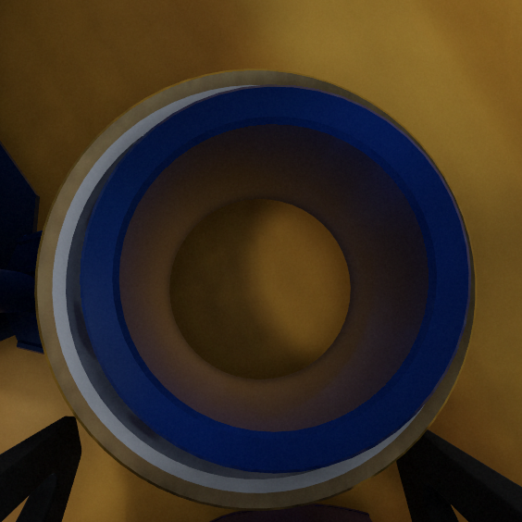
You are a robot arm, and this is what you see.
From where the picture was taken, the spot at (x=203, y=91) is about 0.079 m away.
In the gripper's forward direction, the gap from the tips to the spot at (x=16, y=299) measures 0.018 m.
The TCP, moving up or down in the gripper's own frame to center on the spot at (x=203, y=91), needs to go 0.086 m up.
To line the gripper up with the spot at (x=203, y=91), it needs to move 0.008 m left.
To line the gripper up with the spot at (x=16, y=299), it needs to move 0.064 m left.
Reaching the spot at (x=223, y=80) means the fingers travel 0.004 m left, 0.088 m up and 0.008 m forward.
